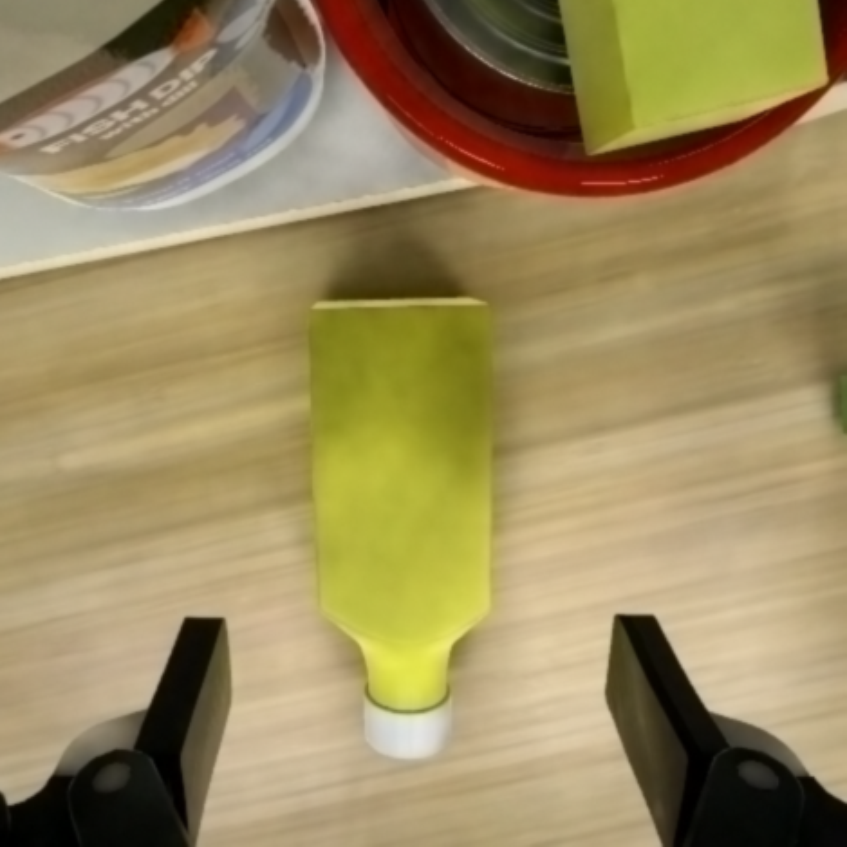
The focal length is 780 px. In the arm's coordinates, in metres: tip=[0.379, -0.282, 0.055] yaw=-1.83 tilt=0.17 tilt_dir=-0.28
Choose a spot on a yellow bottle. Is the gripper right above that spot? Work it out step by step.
Yellow bottle: pixel (434, 486)
Going straight down, the gripper lands at: (410, 543)
Error right in the image ≈ 0.006 m
Error up in the image ≈ 0.016 m
Image right, in the arm's axes = (cos(yaw), sin(yaw)) = (cos(-1.83), sin(-1.83)) = (-0.256, -0.967)
Image up, in the arm's axes = (-sin(yaw), cos(yaw)) = (0.967, -0.256)
Move = error right × image right + error up × image up = 0.006 × (-0.256, -0.967) + 0.016 × (0.967, -0.256) = (0.014, -0.010) m
New position = tip + move = (0.379, -0.282) + (0.014, -0.010) = (0.393, -0.292) m
Length of the move = √(0.014² + (-0.010)²) = 0.017 m
Lined up (within 0.02 m)? 0.017 < 0.02, so yes
